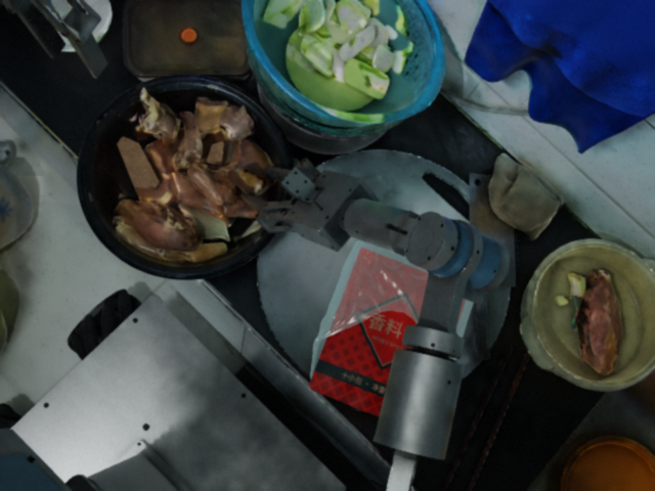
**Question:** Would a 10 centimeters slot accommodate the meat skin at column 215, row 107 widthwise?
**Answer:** yes

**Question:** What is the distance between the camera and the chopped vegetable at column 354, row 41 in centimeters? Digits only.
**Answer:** 105.2

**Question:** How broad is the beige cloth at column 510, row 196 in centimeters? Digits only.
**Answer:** 10.8

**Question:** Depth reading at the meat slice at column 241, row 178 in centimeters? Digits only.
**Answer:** 104.0

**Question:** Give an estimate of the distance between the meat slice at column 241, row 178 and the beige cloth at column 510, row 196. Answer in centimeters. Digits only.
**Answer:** 40.0

